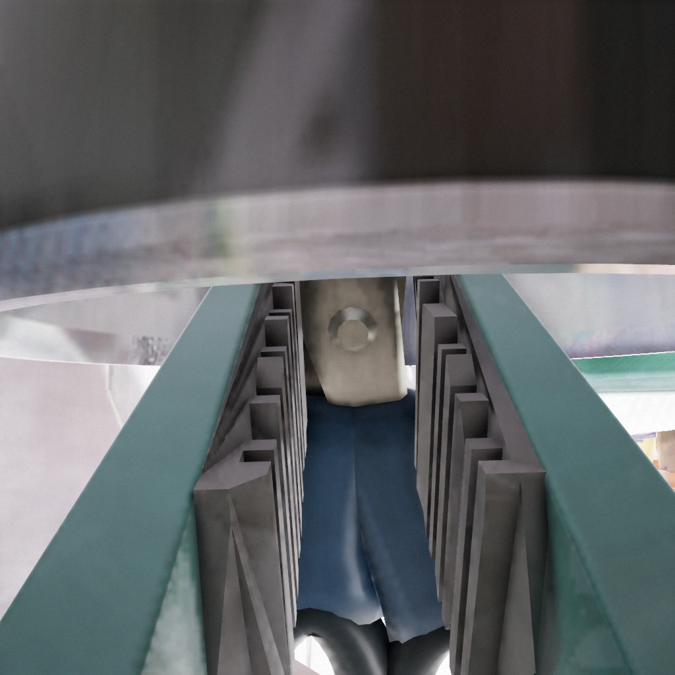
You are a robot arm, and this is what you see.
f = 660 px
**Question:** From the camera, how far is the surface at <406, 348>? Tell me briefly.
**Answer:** 104 mm or so.

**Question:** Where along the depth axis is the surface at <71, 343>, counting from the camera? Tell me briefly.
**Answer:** Close to 77 mm.

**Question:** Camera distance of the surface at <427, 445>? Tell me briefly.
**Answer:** 64 mm.

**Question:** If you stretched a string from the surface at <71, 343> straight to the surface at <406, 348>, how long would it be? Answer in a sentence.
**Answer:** It comes to 50 mm.

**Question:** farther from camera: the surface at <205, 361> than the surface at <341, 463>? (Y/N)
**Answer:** N

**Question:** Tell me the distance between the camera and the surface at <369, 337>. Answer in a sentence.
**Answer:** It's about 83 mm away.

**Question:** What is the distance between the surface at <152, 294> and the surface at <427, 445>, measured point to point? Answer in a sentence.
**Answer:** My estimate is 46 mm.

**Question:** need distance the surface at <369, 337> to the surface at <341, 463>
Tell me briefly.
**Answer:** Looks like 19 mm.

